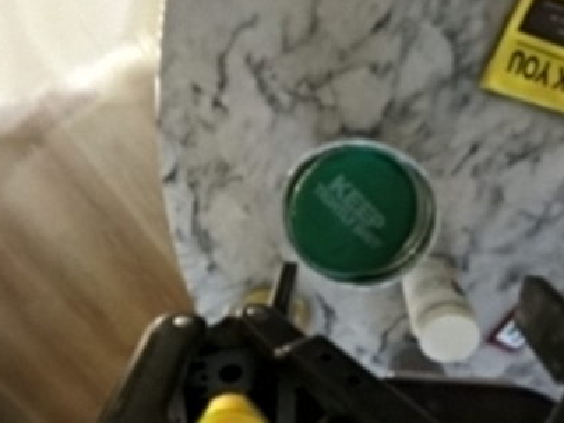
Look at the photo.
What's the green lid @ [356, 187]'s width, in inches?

Best guess: 3.2 in.

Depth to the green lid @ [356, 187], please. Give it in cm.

About 24.5 cm from the camera.

